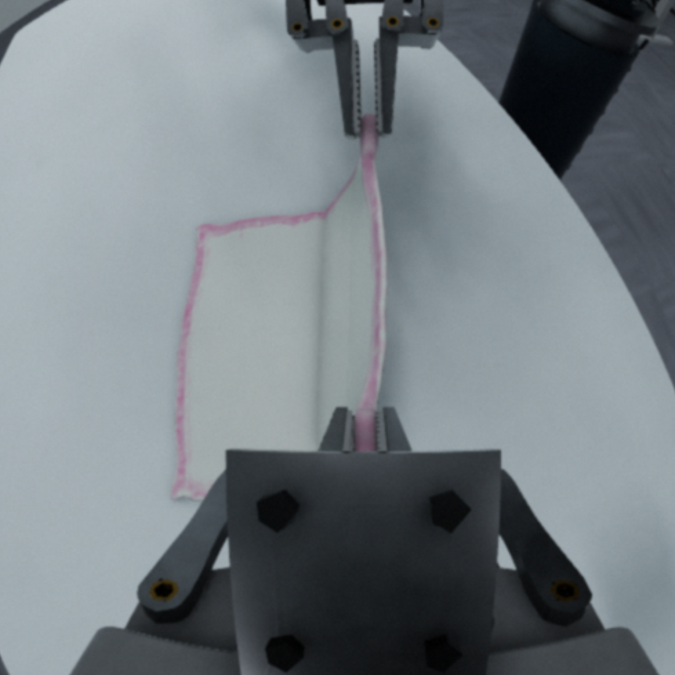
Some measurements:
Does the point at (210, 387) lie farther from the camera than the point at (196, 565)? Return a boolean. True
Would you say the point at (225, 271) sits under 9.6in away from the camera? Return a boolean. False
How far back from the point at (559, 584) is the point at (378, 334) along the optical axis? 5.1in.
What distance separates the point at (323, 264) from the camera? 12.0in.
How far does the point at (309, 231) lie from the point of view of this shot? 12.6in.
